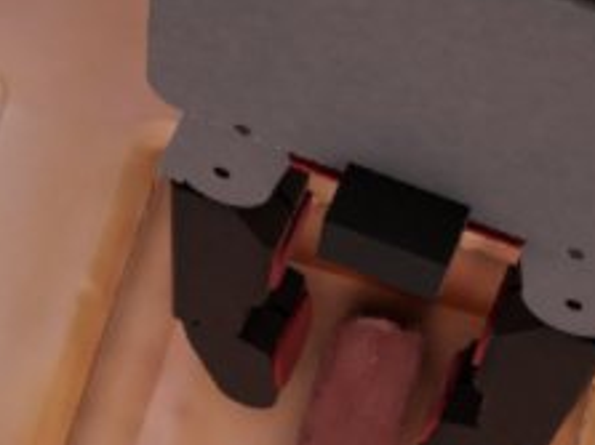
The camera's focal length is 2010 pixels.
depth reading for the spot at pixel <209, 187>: 66.1 centimeters.
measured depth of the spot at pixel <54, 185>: 81.5 centimeters.
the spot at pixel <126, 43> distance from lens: 82.7 centimeters.
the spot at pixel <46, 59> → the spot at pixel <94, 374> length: 13.0 centimeters.
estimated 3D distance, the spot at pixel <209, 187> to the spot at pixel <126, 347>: 17.1 centimeters.
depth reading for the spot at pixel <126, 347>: 81.5 centimeters.
